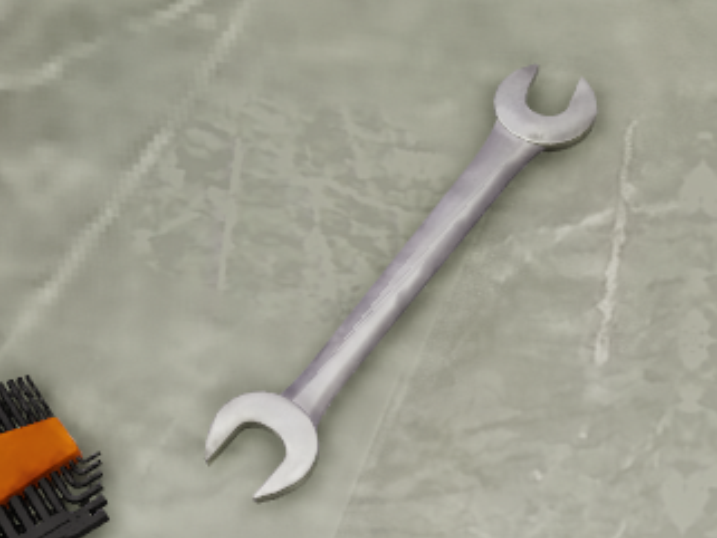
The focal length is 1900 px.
<question>I'm wondering how far the silver wrench near <383, 302> is from the point at <266, 63>. Answer in mm.</question>
<answer>That's roughly 121 millimetres.</answer>
<question>I'm wondering how far the point at <702, 275> is from the point at <68, 74>. Answer in mm.</question>
<answer>That's roughly 265 millimetres.</answer>
<question>I'm wondering how far the point at <244, 333> is from the point at <383, 36>. Answer in mm.</question>
<answer>That's roughly 140 millimetres.</answer>
<question>I'm wondering how far the point at <575, 309> is from the point at <691, 481>. Answer in mm.</question>
<answer>That's roughly 78 millimetres.</answer>
<question>the depth at the point at <244, 333>, in mm?</question>
<answer>I'd say 715 millimetres.</answer>
<question>Find the depth of the silver wrench near <383, 302>. Answer in mm.</question>
<answer>710 millimetres, roughly.</answer>
<question>The point at <383, 36> — depth, in mm?</question>
<answer>It's 772 millimetres away.</answer>
<question>Could you estimate how far the point at <702, 275> is from the camera, in mm?</question>
<answer>Around 714 millimetres.</answer>
